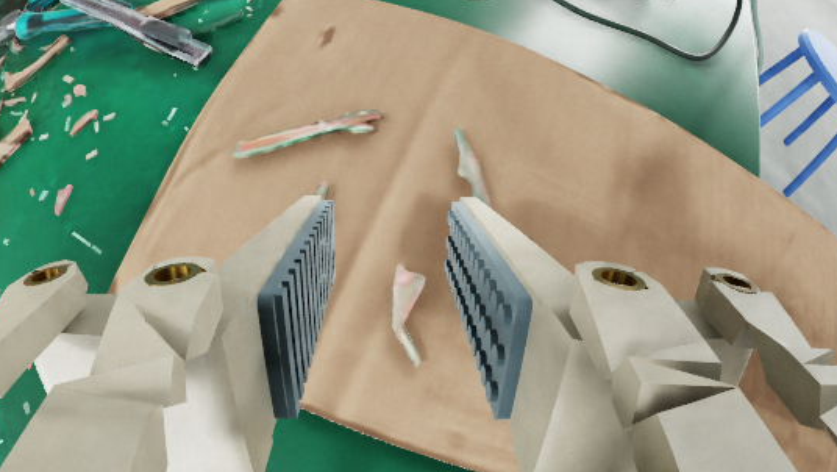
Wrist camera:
gripper-frame in-plane fingertip move to the cardboard scrap near (402,308)	0.4 cm to the right and 2.9 cm down
gripper line-up move for the cardboard offcut near (38,67)	21.1 cm to the left and 8.3 cm up
fingertip offset to the teal pliers near (35,21)	22.7 cm to the left, 12.0 cm up and 13.1 cm forward
Up or down in image to aim the fingers at pixel (413,305)	down
